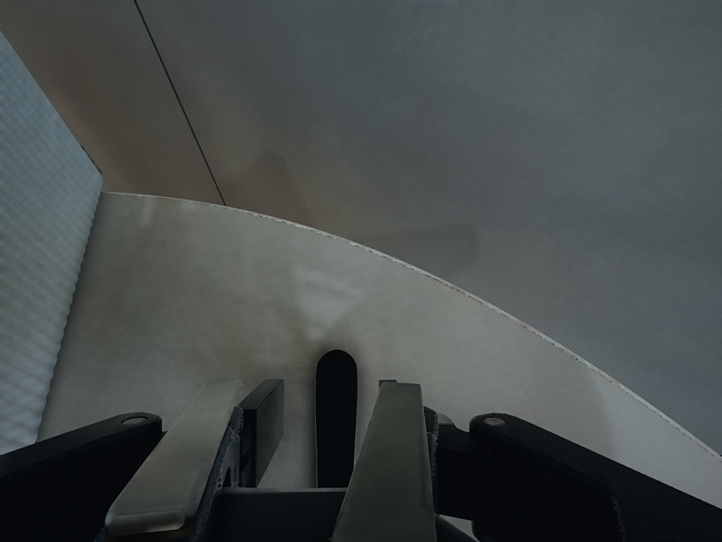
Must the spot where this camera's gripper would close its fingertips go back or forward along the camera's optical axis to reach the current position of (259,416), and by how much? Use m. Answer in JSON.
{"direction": "back", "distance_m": 0.035}

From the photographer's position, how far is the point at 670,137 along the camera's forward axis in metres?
0.282

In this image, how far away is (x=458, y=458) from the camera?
84mm

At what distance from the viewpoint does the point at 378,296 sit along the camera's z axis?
0.612 feet

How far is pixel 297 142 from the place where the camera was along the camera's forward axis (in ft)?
1.790

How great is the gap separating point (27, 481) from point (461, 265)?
511 mm

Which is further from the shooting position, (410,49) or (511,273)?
(511,273)

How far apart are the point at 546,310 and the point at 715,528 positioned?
493 mm

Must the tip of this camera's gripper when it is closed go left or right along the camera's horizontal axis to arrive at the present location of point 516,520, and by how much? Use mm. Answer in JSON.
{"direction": "right", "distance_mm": 46}

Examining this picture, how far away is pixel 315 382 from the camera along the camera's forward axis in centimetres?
15.6

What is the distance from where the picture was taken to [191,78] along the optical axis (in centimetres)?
58.3

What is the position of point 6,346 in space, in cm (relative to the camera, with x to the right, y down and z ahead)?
(-13.8, 2.9, 14.1)

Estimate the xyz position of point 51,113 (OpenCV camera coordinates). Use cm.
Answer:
(-16.5, -8.4, 19.4)

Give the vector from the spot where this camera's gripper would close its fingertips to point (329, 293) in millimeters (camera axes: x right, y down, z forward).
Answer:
(-5, -39, 49)

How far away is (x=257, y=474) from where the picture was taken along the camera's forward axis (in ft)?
0.332

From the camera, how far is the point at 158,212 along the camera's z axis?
0.222m

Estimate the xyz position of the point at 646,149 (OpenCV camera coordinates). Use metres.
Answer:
(0.232, -0.099, 0.296)

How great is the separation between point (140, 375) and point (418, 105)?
0.353 metres

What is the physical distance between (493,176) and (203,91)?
1.578ft

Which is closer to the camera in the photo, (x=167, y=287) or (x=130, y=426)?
(x=130, y=426)

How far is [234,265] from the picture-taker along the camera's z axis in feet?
0.650

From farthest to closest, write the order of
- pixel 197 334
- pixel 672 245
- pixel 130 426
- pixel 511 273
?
pixel 511 273 → pixel 672 245 → pixel 197 334 → pixel 130 426

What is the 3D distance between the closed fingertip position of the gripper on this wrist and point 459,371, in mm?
61

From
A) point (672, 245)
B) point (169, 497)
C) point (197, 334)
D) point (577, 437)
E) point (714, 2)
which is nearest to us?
point (169, 497)

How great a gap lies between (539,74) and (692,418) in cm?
49.7

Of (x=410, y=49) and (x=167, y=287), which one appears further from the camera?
(x=410, y=49)

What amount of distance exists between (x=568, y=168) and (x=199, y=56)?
1.699ft
